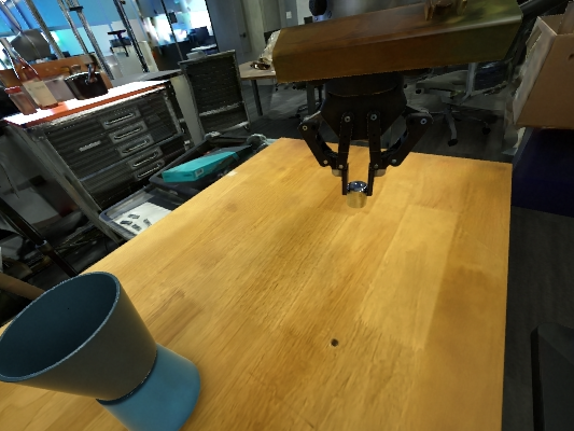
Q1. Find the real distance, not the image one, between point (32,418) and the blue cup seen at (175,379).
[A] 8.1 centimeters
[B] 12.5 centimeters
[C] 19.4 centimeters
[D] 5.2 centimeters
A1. [C]

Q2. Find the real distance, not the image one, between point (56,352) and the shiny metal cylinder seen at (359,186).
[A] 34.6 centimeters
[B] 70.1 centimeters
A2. [A]

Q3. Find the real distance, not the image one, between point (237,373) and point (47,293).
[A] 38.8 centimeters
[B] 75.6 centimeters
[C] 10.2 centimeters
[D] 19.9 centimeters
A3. [D]

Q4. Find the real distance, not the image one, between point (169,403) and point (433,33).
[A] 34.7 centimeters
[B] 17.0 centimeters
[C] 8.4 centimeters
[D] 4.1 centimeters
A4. [A]

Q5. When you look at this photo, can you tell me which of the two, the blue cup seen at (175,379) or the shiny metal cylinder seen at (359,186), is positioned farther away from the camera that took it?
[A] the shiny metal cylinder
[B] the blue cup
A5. [A]

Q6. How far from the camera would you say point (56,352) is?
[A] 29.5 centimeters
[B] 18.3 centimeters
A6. [B]

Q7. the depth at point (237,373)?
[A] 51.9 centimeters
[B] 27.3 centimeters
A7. [B]

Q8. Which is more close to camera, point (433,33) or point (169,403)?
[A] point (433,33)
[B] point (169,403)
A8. [A]

